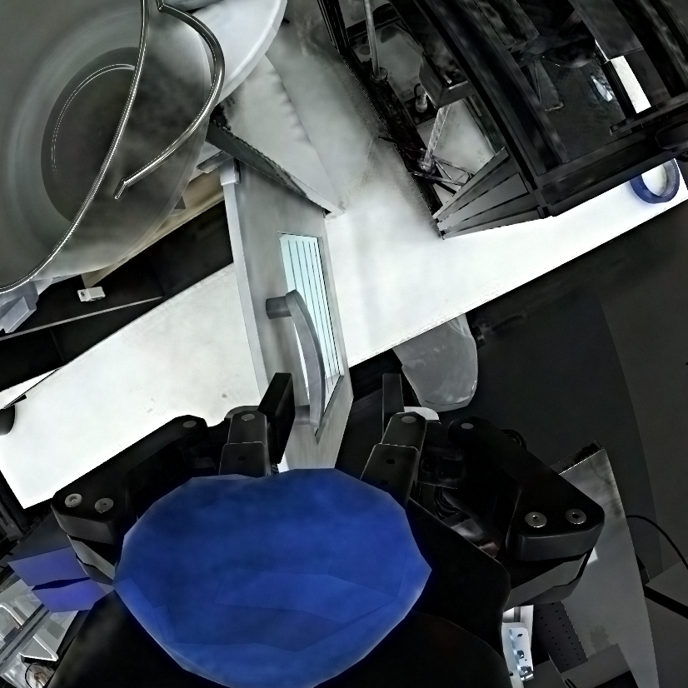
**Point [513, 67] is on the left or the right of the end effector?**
Right

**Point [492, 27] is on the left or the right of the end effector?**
Right

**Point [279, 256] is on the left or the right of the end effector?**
Left

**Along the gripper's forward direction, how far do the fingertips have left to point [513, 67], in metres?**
0.020 m

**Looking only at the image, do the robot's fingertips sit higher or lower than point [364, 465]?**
Higher

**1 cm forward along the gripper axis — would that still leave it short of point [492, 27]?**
Yes

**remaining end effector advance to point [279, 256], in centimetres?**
15.8 cm

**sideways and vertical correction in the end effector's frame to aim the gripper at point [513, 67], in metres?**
0.079 m to the right, 0.147 m up

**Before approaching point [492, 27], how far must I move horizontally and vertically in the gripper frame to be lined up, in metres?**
0.071 m to the right, 0.169 m up

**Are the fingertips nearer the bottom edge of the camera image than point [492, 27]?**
Yes

